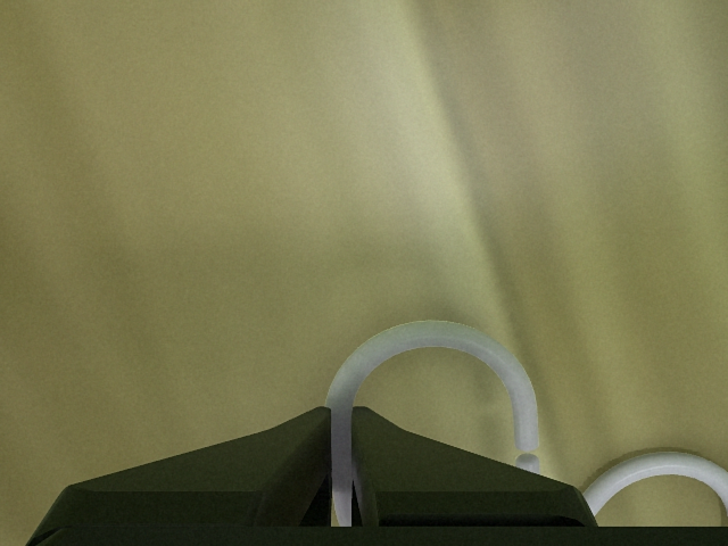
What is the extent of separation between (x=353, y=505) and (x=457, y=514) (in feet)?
0.22

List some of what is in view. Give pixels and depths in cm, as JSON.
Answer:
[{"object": "white plastic ring", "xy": [477, 344], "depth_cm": 13.2}]

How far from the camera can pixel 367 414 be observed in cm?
12.6

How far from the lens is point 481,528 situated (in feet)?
0.20

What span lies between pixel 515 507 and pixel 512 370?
0.231ft

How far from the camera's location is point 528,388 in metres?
0.14

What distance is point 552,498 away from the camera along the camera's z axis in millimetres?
66

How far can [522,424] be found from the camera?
137 millimetres

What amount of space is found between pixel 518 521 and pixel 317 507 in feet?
0.23

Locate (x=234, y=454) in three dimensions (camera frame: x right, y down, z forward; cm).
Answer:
(-1.5, 2.1, 8.7)

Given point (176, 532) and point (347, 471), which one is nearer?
point (176, 532)

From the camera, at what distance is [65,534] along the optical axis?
6.2 cm

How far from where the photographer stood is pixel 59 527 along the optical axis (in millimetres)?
62

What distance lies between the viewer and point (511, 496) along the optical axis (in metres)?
0.07

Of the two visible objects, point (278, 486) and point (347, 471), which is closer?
point (278, 486)

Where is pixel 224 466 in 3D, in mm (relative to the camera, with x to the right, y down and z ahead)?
(-14, 20, 79)

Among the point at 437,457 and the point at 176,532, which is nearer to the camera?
the point at 176,532
